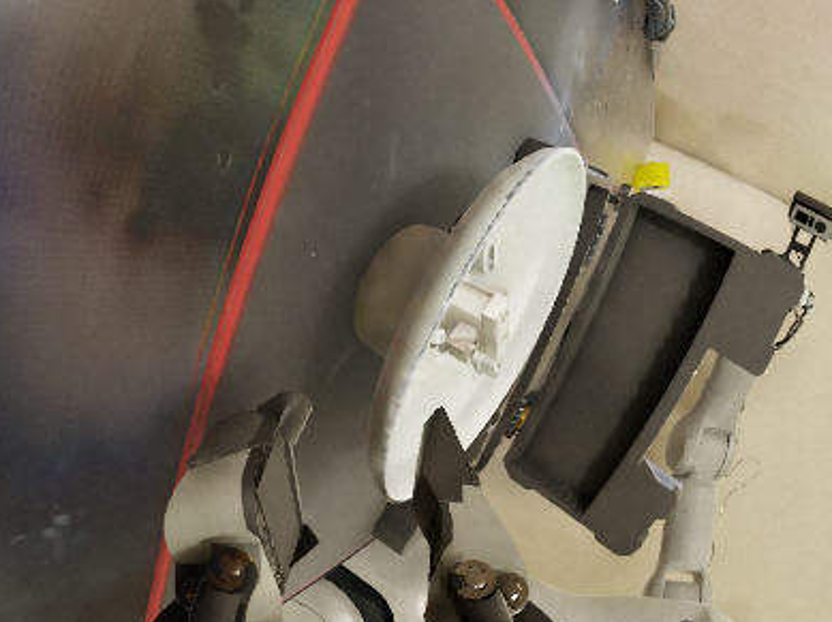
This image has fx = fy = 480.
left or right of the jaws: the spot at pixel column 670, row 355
Looks like right.

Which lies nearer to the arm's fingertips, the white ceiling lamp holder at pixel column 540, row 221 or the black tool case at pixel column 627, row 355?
Go with the white ceiling lamp holder.

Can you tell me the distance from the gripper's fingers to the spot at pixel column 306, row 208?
Distance is 0.064 metres.

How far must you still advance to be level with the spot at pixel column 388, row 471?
Something like 0.007 metres.

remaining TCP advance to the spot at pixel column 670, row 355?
Approx. 0.173 metres.

